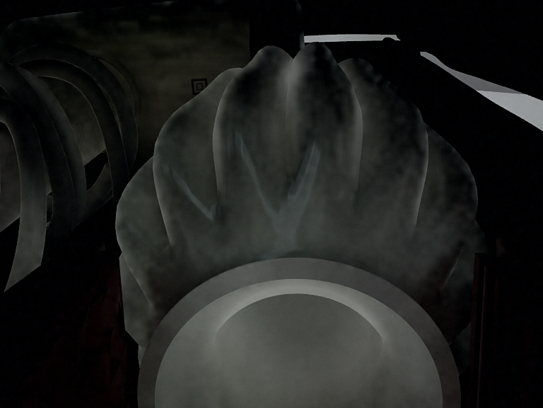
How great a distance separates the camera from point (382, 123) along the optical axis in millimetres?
90

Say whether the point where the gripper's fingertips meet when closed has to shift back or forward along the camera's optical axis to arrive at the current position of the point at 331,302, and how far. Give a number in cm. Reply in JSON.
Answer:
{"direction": "forward", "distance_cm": 3.8}

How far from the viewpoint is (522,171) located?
0.13m

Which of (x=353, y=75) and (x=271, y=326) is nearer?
(x=271, y=326)

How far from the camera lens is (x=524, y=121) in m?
0.14

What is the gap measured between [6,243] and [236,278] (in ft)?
0.49

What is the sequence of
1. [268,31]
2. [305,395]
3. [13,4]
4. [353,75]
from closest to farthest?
[305,395]
[353,75]
[268,31]
[13,4]

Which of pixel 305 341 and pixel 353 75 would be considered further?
pixel 353 75

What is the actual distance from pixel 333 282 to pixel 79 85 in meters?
0.15

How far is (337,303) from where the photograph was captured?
11.4cm

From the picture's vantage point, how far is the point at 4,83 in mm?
151

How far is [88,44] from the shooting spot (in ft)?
0.80

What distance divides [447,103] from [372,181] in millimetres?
140

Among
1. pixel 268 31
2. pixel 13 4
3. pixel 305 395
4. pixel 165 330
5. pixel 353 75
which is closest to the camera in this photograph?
pixel 165 330

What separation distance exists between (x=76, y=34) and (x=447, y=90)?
0.14 m

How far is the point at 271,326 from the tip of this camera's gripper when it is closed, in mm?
31

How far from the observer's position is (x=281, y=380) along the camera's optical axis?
0.09 metres

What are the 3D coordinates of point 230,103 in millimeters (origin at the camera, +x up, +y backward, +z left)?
(14, -89, 6)

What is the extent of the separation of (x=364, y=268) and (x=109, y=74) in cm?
15.1

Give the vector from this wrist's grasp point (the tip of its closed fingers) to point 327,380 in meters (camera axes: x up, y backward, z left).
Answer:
(-0.010, -0.014, -0.005)

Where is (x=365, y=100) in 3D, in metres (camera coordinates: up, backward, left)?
(0.017, -0.104, -0.015)

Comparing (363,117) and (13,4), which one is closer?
(363,117)

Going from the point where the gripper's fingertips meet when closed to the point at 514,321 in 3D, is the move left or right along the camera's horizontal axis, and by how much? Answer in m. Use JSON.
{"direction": "right", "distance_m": 0.019}

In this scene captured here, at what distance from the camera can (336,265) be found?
63mm

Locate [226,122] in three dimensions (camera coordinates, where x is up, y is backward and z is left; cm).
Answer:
(1.1, -8.6, 0.6)

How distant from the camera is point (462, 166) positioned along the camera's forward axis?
9.6 cm

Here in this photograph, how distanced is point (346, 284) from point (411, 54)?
0.24m
